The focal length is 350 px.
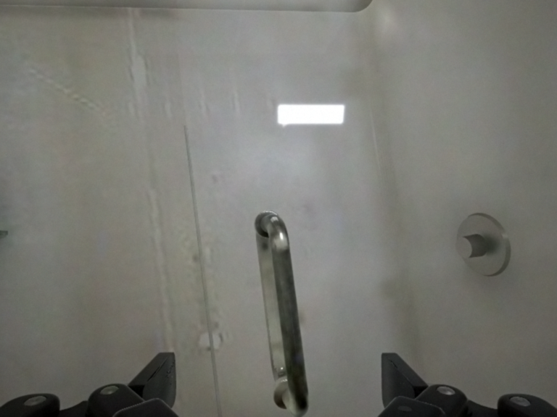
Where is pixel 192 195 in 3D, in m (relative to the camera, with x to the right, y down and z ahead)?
(-0.100, -0.016, 0.406)

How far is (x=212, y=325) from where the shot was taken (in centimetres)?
113.1

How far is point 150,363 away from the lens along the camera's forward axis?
0.433 ft

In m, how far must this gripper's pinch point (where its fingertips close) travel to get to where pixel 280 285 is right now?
0.208

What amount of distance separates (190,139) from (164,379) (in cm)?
110.7

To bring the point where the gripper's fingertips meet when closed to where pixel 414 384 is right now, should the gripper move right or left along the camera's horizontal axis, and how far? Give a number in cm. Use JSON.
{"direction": "right", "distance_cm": 4.4}

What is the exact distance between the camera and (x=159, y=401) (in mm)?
88

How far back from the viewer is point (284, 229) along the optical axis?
1.233ft

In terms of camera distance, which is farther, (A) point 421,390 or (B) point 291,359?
(B) point 291,359

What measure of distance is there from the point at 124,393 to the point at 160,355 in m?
0.042

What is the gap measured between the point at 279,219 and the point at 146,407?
0.302 meters

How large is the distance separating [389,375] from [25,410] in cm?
11.8

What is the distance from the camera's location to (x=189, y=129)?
3.839 feet

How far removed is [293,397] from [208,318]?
0.408 feet

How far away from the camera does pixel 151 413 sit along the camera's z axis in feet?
0.267

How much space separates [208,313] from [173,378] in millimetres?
261

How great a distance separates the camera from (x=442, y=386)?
10.6cm

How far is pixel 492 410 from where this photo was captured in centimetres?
10.2

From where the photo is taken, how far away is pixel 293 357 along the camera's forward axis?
1.188 ft

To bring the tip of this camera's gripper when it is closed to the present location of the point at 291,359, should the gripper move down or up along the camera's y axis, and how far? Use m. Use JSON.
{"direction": "down", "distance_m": 0.085}

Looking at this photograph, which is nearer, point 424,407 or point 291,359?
point 424,407

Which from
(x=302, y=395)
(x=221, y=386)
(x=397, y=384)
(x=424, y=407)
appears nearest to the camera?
(x=424, y=407)

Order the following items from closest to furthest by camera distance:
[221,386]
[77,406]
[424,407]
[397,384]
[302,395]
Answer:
[424,407] < [77,406] < [397,384] < [302,395] < [221,386]

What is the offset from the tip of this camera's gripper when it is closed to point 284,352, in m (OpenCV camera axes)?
(0.007, 0.080, 0.208)

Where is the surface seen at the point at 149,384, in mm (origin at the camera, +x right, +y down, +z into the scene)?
(-43, 59, 116)

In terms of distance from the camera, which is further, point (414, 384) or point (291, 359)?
point (291, 359)

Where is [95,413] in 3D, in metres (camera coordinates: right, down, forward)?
(-0.049, 0.055, 0.093)
